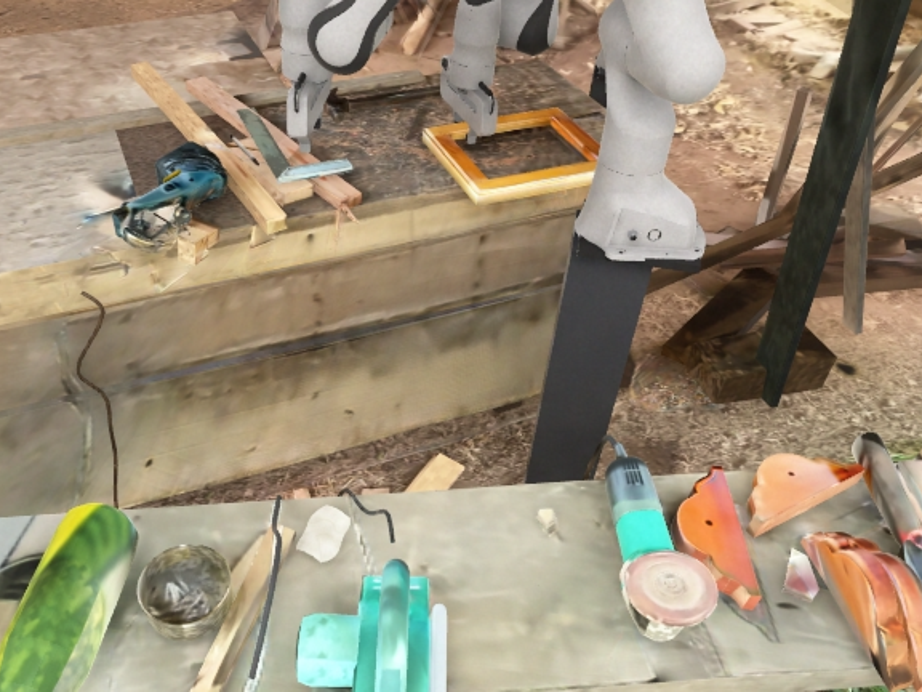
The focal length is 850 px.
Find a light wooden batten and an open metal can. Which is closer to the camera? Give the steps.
Light wooden batten: at (255, 189), depth ≈ 157.5 cm
Open metal can: at (200, 598), depth ≈ 98.9 cm
Compare the depths: 98.9 < 157.5
Answer: open metal can
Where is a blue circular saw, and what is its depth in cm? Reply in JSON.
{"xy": [176, 197], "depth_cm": 147.4}
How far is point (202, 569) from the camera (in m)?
1.019
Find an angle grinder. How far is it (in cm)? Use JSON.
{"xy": [669, 588], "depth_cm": 92.6}
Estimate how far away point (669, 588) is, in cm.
92.6
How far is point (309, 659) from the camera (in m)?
0.868
